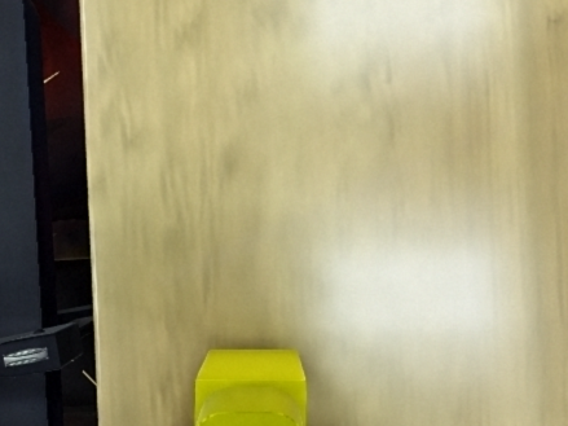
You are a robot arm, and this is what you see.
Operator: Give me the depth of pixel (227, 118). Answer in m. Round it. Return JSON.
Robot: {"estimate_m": 0.18}
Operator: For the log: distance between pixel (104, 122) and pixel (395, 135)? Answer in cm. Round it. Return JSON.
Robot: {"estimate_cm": 10}
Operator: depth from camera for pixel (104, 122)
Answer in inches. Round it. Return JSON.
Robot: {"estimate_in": 7}
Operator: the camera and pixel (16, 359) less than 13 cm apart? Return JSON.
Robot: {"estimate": false}
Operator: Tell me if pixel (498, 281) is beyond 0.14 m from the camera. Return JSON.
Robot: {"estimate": true}
